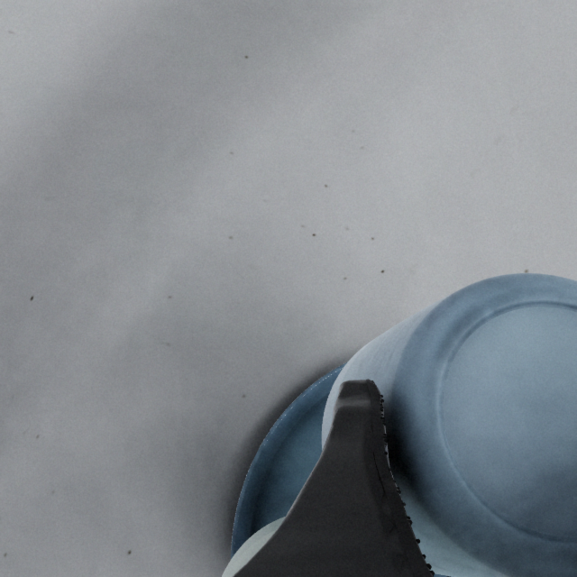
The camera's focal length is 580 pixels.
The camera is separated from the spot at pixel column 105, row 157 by 314 millimetres.
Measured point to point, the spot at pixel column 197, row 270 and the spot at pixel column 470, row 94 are 176 millimetres apart.
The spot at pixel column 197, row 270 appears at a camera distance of 294 millimetres.
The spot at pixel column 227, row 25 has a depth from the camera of 336 millimetres.
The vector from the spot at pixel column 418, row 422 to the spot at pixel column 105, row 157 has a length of 262 millimetres.
